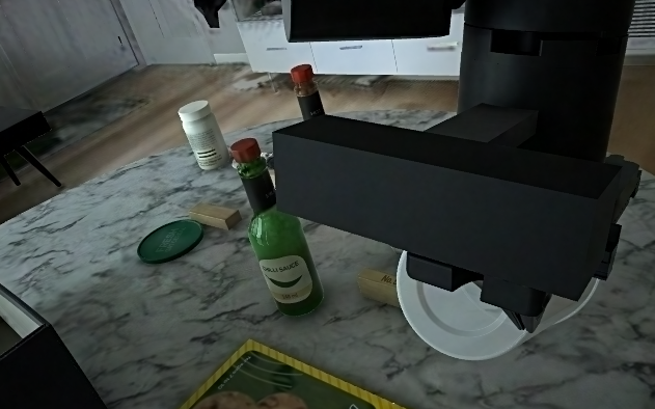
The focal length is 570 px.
Depth of the green round lid at (158, 245) from the viewer (cm)? Round it.
Answer: 72
How much distance lies between the white bottle at (203, 143) and the brown sauce bottle at (302, 90), point to point (cm)? Round it.
Answer: 29
If I'm looking through this camera, how far away is the white bottle at (203, 143) (cm)? Round it.
Answer: 85
From the green bottle at (277, 266), how far is the green round lid at (158, 245) (cm)? Round it.
Answer: 26
How far would I have to move to get from point (198, 323) to point (151, 355) in a straight line (cm)? Round it.
Answer: 5
